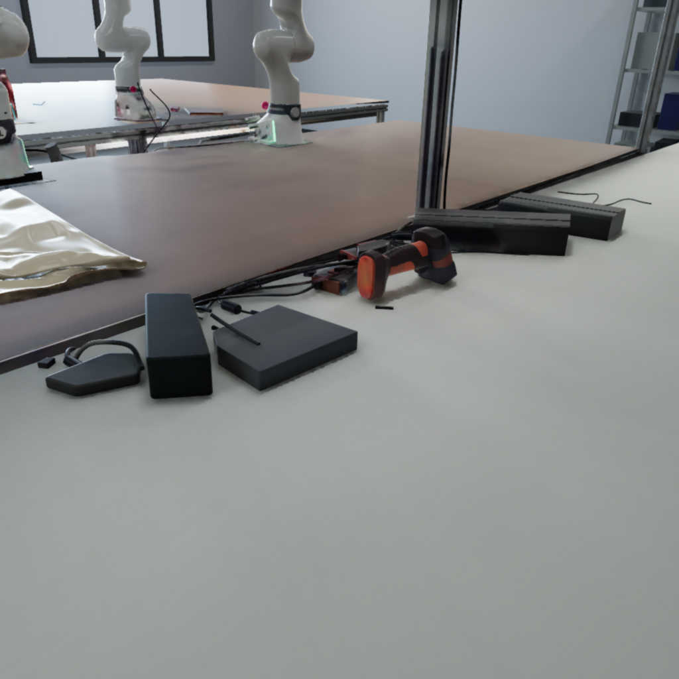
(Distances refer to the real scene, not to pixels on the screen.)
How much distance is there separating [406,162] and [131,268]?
4.213 ft

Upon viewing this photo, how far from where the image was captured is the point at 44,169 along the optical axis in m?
1.858

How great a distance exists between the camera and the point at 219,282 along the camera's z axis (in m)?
1.054

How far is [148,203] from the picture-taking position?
152.8 centimetres

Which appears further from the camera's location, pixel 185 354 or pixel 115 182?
pixel 115 182

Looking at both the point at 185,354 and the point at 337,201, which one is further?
the point at 337,201

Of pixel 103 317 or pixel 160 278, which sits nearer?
pixel 103 317

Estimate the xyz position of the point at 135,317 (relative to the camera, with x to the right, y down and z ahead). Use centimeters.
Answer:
(-29.5, -3.2, 92.1)

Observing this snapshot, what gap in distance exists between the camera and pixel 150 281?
1.052m

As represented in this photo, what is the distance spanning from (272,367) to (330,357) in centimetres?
9.9

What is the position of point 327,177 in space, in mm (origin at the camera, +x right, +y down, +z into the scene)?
(-34, -475, 1863)

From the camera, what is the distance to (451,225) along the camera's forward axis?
4.145 ft

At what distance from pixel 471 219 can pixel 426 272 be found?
0.811 ft

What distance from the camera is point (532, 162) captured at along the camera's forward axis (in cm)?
217.8

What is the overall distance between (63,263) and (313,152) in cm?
138.2

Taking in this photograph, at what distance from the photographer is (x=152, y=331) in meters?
0.779

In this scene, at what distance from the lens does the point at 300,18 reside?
223.3 centimetres
